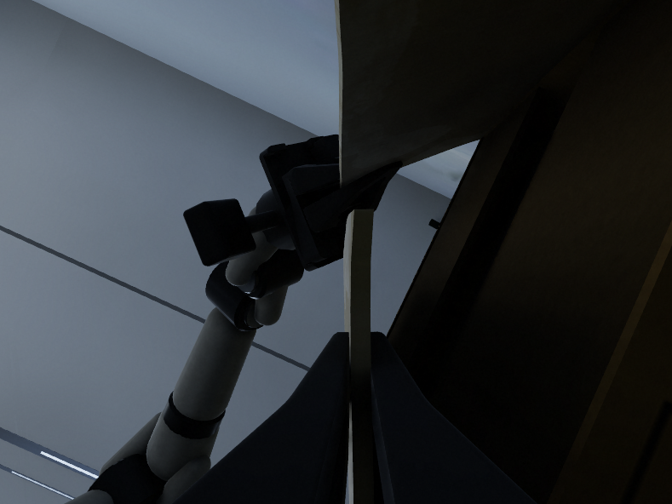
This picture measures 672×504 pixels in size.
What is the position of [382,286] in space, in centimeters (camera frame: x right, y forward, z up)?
(16.1, 180.1, -11.6)

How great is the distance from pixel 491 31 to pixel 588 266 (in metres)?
0.094

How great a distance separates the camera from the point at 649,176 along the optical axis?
4.51 inches

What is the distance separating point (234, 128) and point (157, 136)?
25.7 cm

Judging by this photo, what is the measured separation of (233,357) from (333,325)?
4.136ft

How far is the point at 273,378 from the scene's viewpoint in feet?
5.974

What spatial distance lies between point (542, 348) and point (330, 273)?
1680 mm

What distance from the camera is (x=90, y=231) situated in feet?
5.999

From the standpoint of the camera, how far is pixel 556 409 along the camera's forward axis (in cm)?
10.8

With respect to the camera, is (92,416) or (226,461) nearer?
(226,461)

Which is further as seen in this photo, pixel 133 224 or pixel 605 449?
pixel 133 224

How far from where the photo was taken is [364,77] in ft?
0.579

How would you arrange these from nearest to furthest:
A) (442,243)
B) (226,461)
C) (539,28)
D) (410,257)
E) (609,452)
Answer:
(226,461), (609,452), (539,28), (442,243), (410,257)

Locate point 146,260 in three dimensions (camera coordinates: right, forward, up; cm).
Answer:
(-63.1, 182.5, -2.9)

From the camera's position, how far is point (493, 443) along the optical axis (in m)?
0.131

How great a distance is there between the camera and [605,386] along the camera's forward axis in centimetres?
9.2

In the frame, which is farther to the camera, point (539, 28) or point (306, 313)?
point (306, 313)

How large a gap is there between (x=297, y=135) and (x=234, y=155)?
222 mm

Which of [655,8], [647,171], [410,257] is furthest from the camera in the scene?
[410,257]

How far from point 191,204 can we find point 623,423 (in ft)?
5.958

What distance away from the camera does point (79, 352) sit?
1.840m

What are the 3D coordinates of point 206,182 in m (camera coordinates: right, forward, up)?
(-0.433, 1.812, 0.235)

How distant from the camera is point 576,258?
133mm
